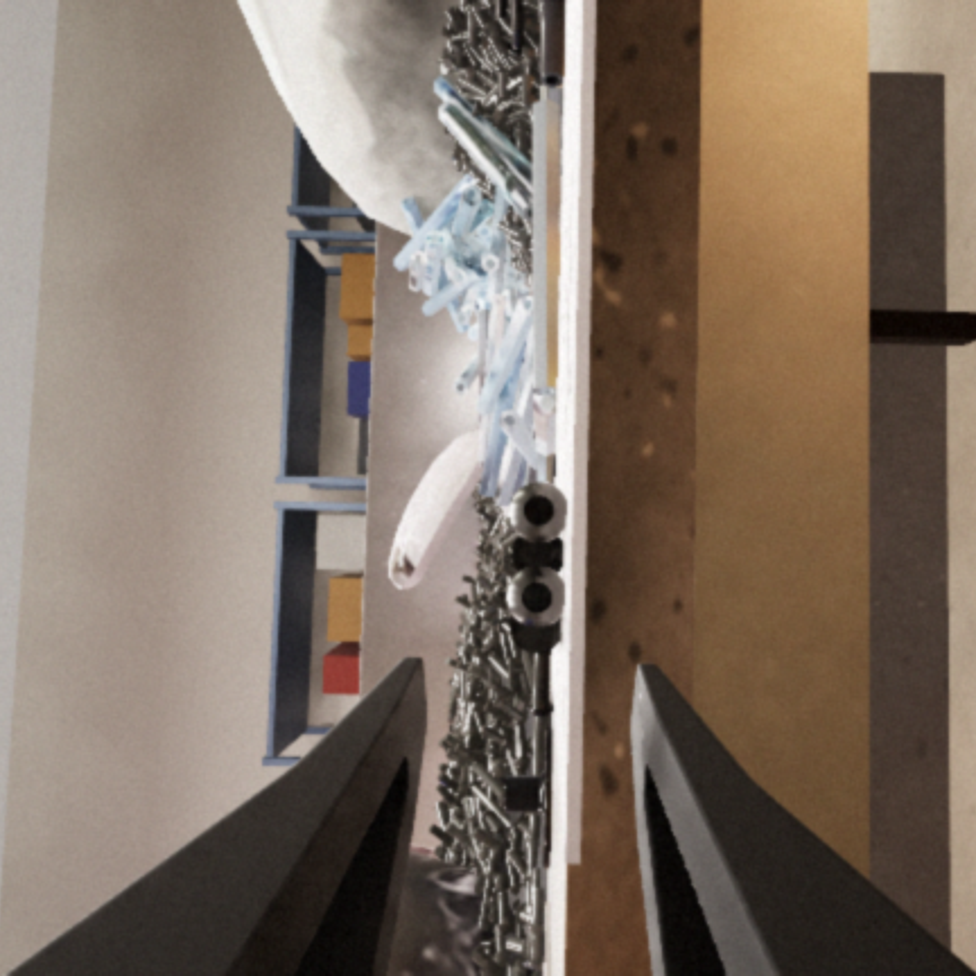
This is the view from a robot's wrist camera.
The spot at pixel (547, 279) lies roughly 0.328 m from the fingertips.
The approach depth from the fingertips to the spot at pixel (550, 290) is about 0.324 m.
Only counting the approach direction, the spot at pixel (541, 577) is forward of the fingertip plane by 0.042 m.
